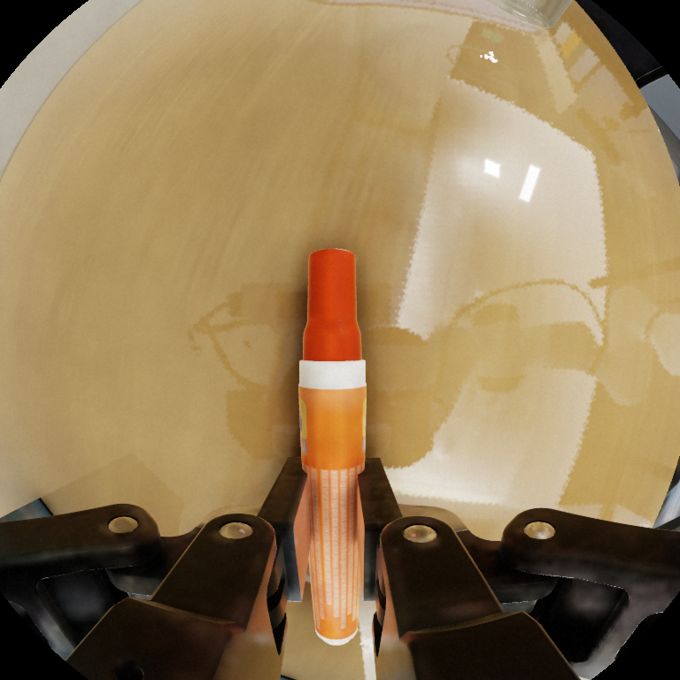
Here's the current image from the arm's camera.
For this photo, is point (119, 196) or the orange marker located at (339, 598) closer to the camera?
The orange marker located at (339, 598), by the look of it.
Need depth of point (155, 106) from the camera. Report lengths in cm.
Estimated at 8.6 centimeters.
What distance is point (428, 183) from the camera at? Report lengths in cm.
I'd estimate 8.8 centimeters.
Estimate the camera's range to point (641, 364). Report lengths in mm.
About 89 millimeters from the camera.
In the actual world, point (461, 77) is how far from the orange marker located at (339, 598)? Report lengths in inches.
They're about 8.4 inches apart.
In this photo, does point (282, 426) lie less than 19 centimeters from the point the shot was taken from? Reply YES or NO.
YES
